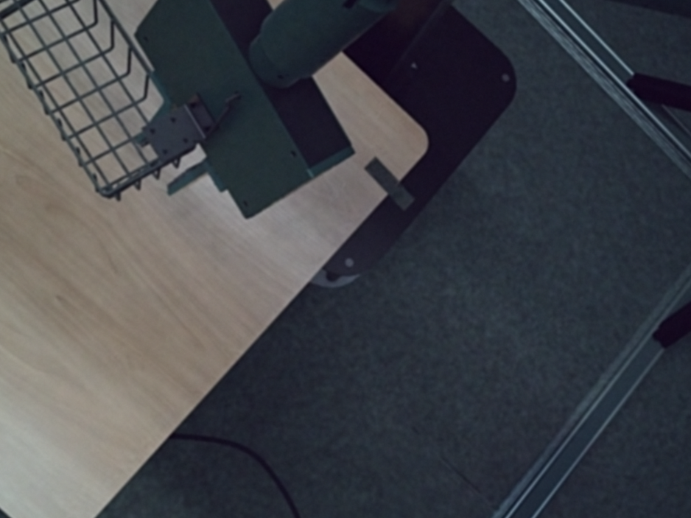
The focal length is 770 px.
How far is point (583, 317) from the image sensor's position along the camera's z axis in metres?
1.62

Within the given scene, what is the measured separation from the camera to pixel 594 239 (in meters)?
1.67

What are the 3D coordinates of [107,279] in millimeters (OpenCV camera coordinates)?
(-242, 21, 781)

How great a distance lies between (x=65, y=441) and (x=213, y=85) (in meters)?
0.42

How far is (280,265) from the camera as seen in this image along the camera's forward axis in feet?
2.72

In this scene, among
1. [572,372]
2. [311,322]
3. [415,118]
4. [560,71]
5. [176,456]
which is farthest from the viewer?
[560,71]

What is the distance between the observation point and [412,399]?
1495mm

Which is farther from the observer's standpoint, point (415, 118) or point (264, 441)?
point (264, 441)

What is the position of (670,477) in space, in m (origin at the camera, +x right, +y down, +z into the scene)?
(0.671, 0.450, 1.596)

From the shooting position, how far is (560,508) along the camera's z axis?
4.997 ft

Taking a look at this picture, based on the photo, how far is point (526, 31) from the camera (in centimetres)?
173.7

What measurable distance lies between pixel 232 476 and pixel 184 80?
1011 millimetres

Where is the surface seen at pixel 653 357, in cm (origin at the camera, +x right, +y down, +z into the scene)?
(63.3, 20.1, 158.8)

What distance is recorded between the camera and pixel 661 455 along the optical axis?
1601mm

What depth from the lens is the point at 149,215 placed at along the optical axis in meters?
0.81

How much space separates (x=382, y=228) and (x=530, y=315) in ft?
1.91

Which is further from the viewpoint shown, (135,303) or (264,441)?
(264,441)

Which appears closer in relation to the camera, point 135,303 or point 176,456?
point 135,303

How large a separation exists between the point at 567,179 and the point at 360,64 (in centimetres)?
83.6

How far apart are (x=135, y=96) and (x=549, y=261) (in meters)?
1.05

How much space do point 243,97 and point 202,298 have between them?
0.36 metres

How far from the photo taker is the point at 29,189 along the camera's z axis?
77.9 cm

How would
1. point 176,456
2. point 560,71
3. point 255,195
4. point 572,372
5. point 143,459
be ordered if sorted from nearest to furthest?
point 255,195
point 143,459
point 176,456
point 572,372
point 560,71
